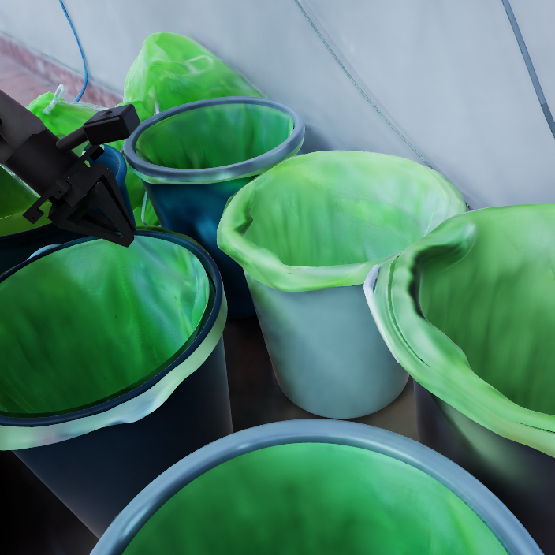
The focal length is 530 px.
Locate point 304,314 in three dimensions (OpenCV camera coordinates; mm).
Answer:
(29, 40, 572)

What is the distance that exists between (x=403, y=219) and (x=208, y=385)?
33.9 centimetres

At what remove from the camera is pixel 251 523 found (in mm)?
382

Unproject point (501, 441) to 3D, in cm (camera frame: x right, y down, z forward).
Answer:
(15.6, 11.4, 37.0)

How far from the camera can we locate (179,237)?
0.563 m

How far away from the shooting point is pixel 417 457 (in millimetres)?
331

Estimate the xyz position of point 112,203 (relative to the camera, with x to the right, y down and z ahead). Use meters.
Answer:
(-0.173, -0.078, 0.553)

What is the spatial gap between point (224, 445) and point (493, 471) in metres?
0.206

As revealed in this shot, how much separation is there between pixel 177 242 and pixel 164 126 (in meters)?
0.347

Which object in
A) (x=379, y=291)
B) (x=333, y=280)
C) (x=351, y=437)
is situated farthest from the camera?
(x=333, y=280)

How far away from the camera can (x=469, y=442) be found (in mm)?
401

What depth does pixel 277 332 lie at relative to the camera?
0.627 metres

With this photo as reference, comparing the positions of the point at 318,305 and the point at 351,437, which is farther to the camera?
the point at 318,305

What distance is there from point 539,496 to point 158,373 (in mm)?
303

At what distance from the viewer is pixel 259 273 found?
53.3 centimetres

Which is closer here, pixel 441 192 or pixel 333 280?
pixel 333 280

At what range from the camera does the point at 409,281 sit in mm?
438

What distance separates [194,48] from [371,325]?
678 mm

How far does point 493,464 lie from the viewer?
15.52 inches

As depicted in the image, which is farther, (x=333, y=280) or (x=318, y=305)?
(x=318, y=305)

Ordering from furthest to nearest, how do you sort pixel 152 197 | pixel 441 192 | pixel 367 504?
pixel 152 197
pixel 441 192
pixel 367 504

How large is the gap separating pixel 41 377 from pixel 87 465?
7.08 inches

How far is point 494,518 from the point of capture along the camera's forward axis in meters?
0.296
